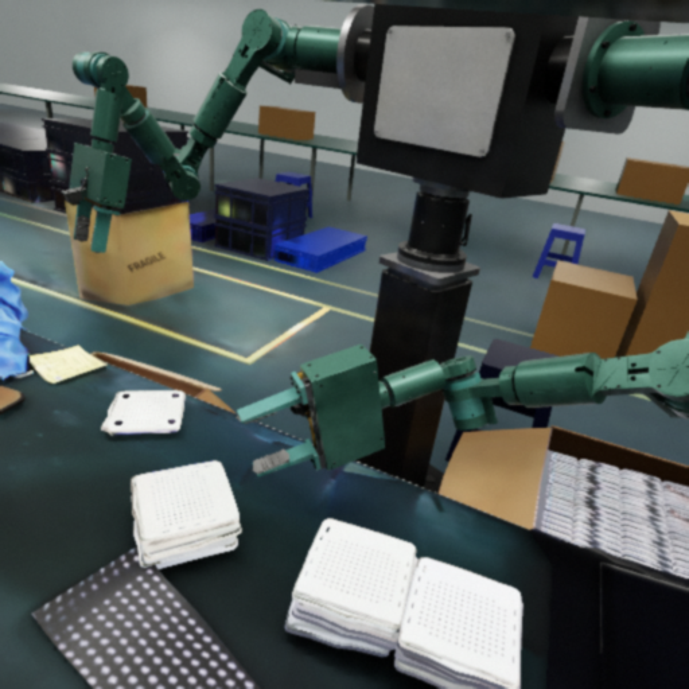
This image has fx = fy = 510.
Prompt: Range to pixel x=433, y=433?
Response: 117.8 centimetres

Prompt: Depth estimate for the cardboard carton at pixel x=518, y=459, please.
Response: 118.7 centimetres

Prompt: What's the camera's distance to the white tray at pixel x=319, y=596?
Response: 53.1 centimetres

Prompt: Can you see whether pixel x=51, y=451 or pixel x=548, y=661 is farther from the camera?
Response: pixel x=51, y=451

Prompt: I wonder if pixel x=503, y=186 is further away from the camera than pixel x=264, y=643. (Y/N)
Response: Y

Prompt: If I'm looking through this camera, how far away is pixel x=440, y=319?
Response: 99.2 centimetres

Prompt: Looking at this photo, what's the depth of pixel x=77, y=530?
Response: 66.3 centimetres

